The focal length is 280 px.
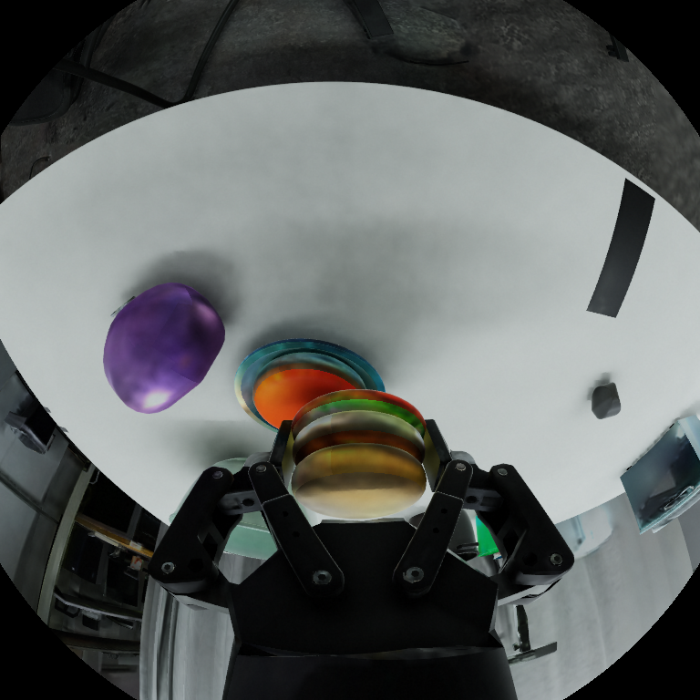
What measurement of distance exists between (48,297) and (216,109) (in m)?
0.206

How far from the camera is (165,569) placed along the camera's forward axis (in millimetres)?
55

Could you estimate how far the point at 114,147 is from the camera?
0.283ft

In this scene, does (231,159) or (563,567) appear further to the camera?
(231,159)

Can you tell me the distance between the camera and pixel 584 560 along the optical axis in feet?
2.001

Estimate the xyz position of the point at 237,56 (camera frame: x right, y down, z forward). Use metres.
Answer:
(-0.341, -0.892, 0.469)

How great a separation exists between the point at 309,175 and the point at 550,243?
141 millimetres

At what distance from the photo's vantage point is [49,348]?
0.167 m

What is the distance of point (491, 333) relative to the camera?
0.172 metres

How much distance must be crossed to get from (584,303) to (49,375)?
52.1cm

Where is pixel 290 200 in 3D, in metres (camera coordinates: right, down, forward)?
(-0.029, -0.072, 0.120)

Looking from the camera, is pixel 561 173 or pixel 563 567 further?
pixel 561 173

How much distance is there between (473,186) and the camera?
0.115 metres

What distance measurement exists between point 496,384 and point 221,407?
0.223 metres

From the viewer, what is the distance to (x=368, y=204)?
12.3 cm

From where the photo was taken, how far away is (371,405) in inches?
4.99

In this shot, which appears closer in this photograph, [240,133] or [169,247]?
[240,133]
